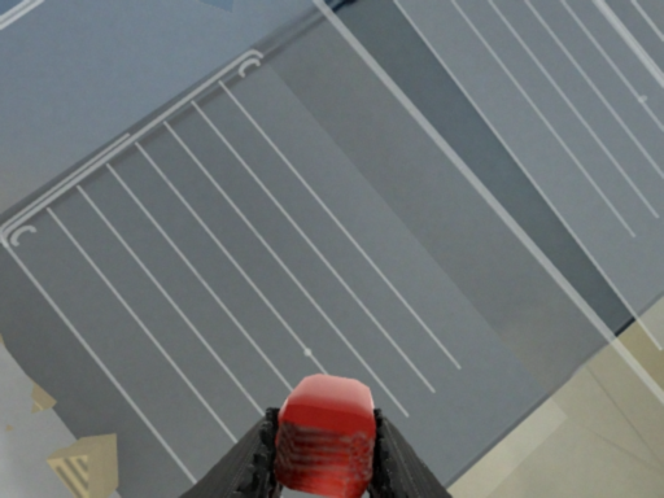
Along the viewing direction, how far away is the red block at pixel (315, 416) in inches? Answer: Approx. 2.9 inches
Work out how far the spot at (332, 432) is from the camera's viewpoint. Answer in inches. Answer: Approx. 2.9 inches
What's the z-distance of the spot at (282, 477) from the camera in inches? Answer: Approx. 2.9 inches
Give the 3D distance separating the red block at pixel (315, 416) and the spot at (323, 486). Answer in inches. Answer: Approx. 0.6 inches
